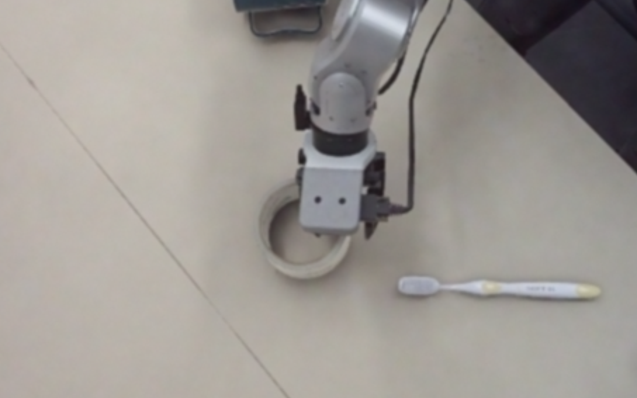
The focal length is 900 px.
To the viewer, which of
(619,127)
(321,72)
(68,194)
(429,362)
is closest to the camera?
(321,72)

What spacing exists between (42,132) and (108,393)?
11.16 inches

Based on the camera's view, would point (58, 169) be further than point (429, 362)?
Yes

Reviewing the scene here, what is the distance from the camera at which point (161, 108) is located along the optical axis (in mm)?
942

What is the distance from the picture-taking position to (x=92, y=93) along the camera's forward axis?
951mm

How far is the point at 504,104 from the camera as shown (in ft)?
3.00

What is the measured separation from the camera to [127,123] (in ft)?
3.09

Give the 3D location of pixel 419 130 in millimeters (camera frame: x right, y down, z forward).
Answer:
(101, -69, 916)

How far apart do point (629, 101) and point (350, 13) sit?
116.3cm

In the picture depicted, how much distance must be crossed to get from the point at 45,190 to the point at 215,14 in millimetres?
257

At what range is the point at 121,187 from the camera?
0.93 m

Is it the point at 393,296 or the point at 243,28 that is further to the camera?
the point at 243,28

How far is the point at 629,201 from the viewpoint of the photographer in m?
0.89

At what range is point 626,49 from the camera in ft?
5.69

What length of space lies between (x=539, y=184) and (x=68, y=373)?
0.50 meters

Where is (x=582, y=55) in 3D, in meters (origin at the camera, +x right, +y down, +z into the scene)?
(0.495, -0.268, 1.739)

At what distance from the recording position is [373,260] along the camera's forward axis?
35.04 inches
